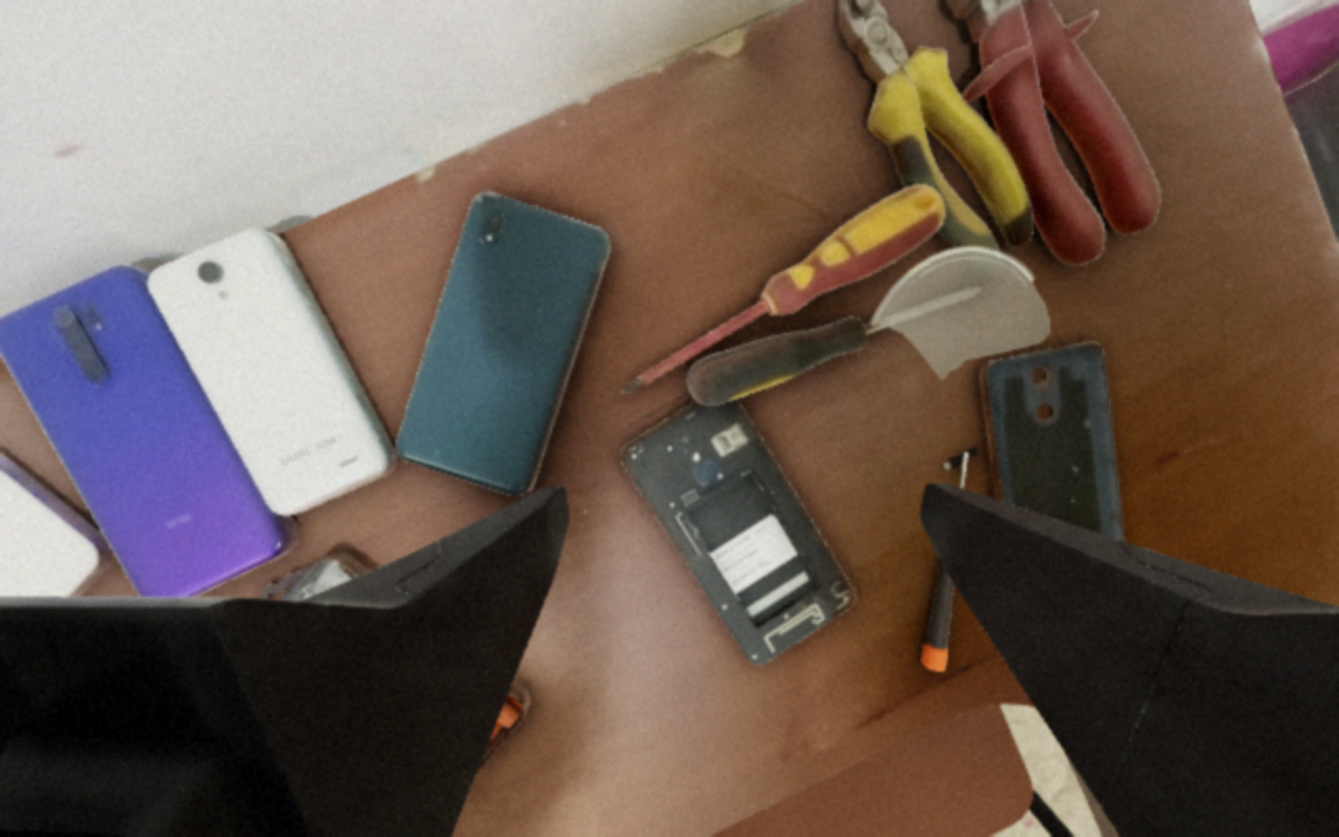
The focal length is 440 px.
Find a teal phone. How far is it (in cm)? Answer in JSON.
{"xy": [522, 358], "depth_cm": 22.1}
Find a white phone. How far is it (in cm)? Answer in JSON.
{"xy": [268, 390], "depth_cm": 21.4}
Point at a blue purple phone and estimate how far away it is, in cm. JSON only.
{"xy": [103, 392], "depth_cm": 21.1}
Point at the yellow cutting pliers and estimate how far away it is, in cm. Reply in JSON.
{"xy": [919, 84], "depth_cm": 22.5}
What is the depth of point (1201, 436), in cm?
25.4
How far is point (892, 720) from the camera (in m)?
0.251
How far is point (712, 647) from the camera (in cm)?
24.3
